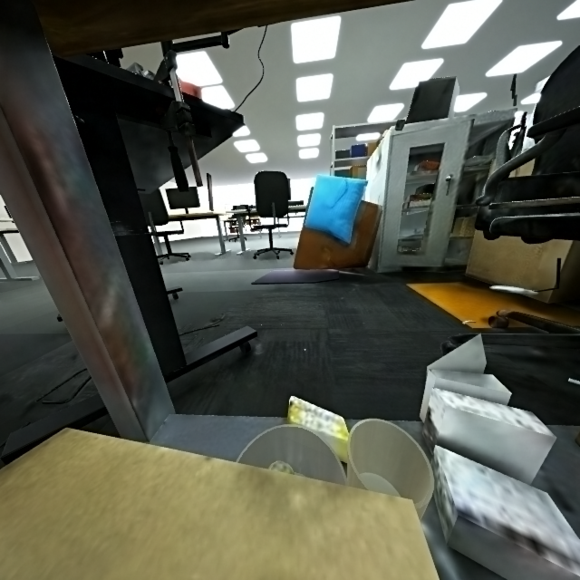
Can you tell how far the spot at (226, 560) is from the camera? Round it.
Roughly 13 centimeters
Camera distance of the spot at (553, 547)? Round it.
Roughly 16 centimeters
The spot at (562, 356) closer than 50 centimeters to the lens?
No
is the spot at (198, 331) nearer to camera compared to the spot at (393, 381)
No
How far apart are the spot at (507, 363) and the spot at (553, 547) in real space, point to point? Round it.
Roughly 68 centimeters
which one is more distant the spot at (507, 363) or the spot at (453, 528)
The spot at (507, 363)
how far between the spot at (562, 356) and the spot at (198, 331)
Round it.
Roughly 140 centimeters
